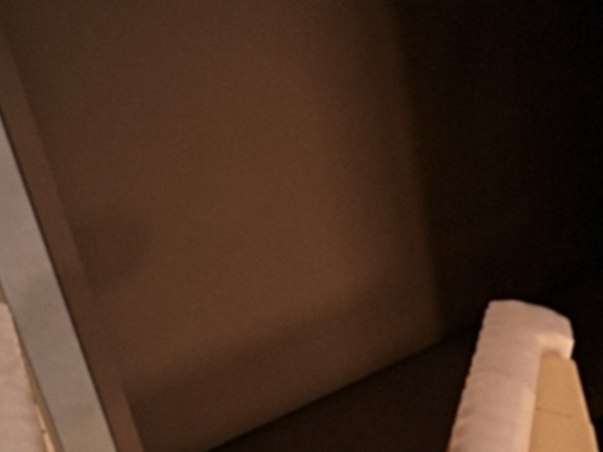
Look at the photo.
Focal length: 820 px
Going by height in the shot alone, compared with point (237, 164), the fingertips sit lower.
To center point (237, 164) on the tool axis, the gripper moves 0.6 cm left and 4.2 cm down.
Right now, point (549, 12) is 33.9 cm from the gripper tips.
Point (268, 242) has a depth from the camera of 42.2 cm.
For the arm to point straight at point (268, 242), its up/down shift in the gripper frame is 8.5 cm down.
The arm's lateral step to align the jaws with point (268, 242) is 0.9 cm right.
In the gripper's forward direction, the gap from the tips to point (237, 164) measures 20.4 cm.
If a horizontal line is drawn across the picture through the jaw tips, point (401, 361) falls below it.
